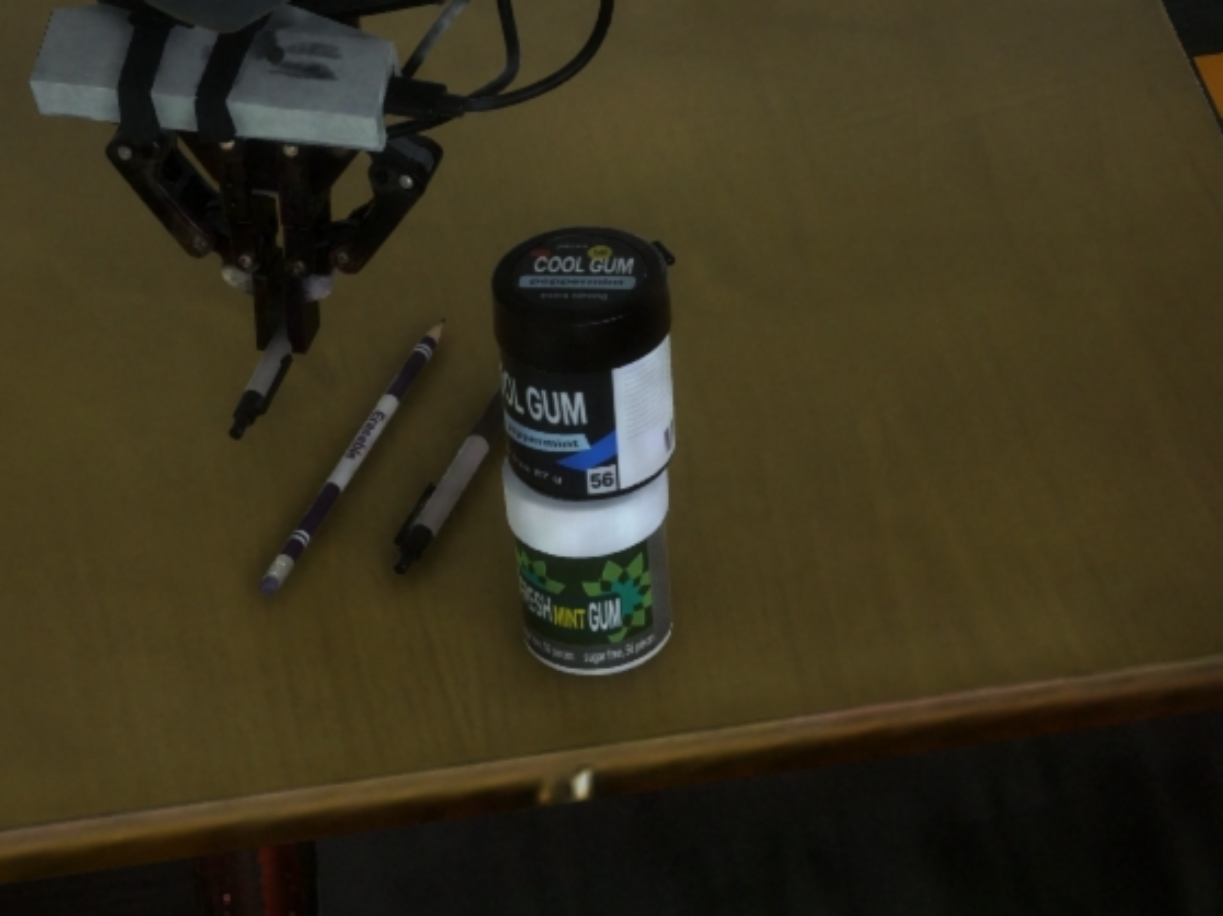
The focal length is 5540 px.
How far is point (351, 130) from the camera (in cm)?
200.3
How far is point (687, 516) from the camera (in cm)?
214.6
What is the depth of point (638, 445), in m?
2.01
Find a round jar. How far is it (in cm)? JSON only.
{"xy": [581, 610], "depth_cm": 204.8}
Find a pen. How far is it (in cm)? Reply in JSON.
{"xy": [272, 360], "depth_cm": 216.8}
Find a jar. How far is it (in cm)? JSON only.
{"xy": [608, 417], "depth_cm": 199.6}
